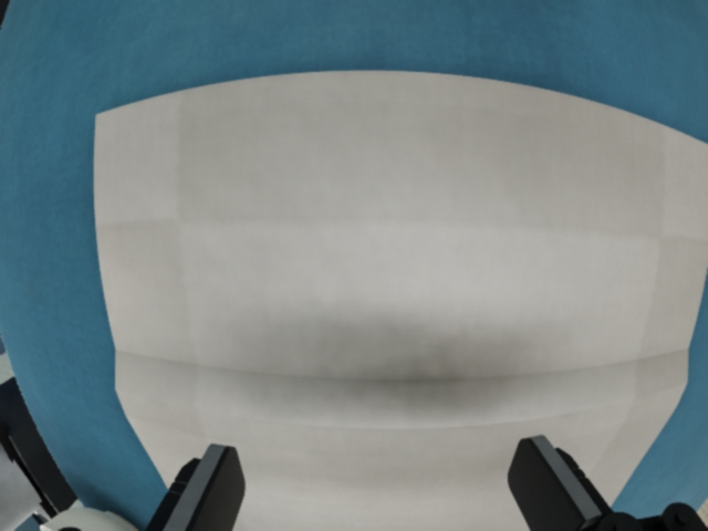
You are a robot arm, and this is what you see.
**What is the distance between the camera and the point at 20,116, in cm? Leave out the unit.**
10.3

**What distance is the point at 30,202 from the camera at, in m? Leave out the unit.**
0.113

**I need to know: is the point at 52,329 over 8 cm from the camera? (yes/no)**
yes

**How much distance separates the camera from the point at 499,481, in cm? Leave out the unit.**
12.3

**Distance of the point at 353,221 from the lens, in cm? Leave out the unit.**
10.5

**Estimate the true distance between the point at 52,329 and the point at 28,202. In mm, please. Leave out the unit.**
73

